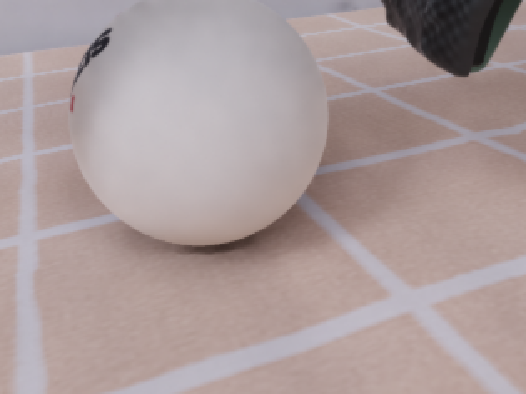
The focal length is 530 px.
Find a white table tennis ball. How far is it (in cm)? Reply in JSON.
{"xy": [247, 122], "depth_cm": 6.6}
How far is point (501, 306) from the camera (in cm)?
6.7
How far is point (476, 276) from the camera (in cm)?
7.3
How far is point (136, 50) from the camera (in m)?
0.068
